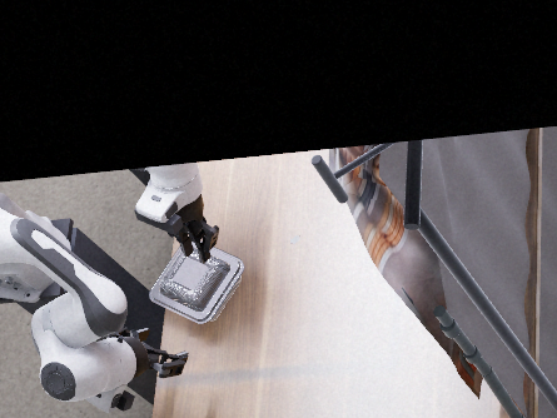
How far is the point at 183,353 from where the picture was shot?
3.25m

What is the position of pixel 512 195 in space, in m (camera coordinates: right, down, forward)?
(0.422, -0.024, 3.167)

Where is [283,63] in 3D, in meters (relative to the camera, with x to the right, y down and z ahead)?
(0.004, -0.132, 1.595)

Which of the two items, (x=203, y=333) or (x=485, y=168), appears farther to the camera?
(x=203, y=333)

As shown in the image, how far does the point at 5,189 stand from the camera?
4.87 m

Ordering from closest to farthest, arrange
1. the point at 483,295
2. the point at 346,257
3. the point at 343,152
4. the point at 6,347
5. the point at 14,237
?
the point at 343,152, the point at 483,295, the point at 14,237, the point at 346,257, the point at 6,347

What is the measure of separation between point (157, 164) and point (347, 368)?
1.65 meters

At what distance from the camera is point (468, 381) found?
118.93 inches

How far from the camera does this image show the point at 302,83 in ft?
5.18

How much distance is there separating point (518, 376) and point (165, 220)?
2.243ft

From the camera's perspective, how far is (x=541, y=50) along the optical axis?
149.7 centimetres

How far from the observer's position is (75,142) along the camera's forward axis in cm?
165.3

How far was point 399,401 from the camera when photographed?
3.18 metres

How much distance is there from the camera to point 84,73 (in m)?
1.68

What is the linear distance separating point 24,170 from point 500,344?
4.762ft

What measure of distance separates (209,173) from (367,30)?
199.5 centimetres

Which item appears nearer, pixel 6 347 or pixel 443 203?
pixel 443 203

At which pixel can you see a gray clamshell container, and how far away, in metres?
(189, 293), 3.350 metres
